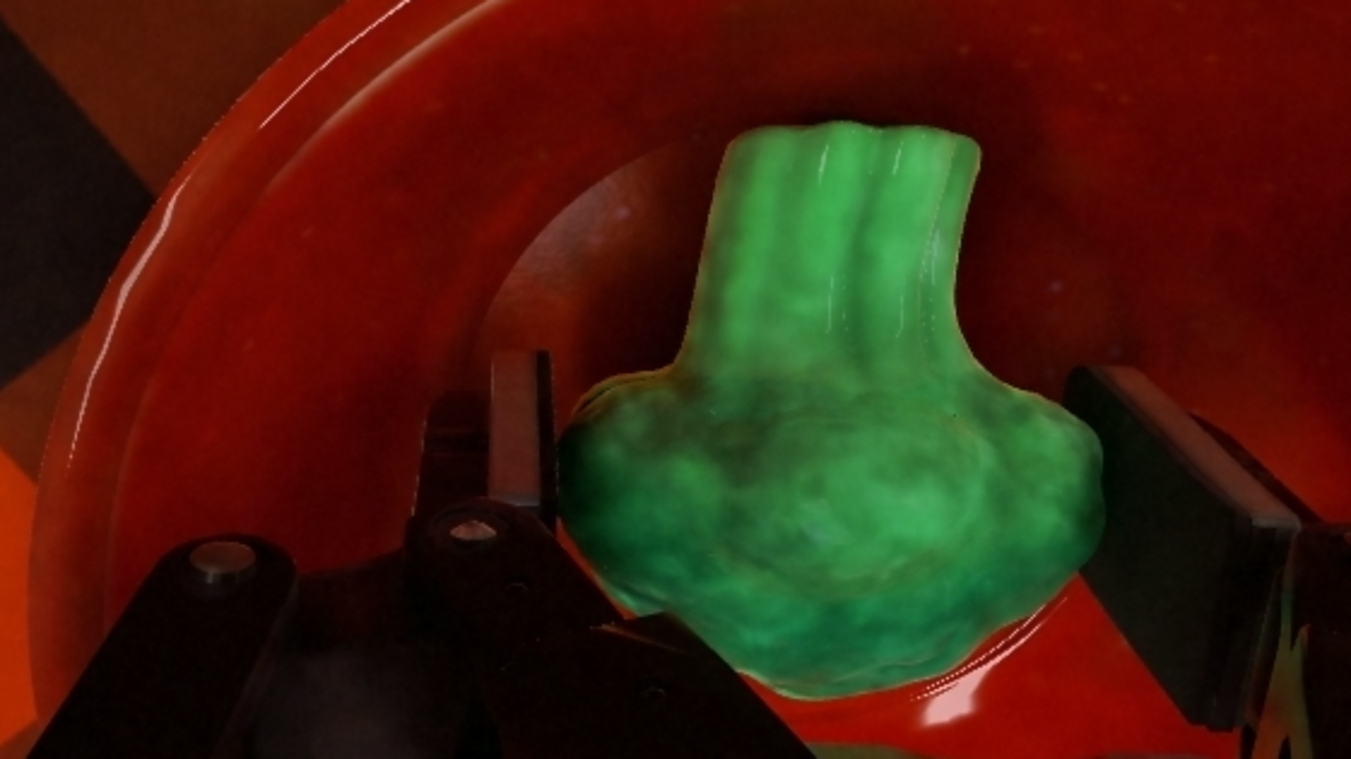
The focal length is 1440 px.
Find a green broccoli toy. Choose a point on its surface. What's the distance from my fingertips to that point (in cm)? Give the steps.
Where the fingertips would meet: pixel (787, 416), depth ≈ 17.2 cm
Green broccoli toy: pixel (783, 473), depth ≈ 13.3 cm
Ahead = object depth − fingertip depth = 13.3 − 17.2 = -3.9 cm
Right of the fingertips ≈ -0.8 cm
Down from the fingertips ≈ 0.1 cm
Total distance = √(ahead² + right² + down²) = √((-3.9)² + (-0.8)² + 0.1²) = 4.0 cm
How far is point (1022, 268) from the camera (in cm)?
17.5
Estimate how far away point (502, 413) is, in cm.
14.4
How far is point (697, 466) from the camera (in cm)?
13.9
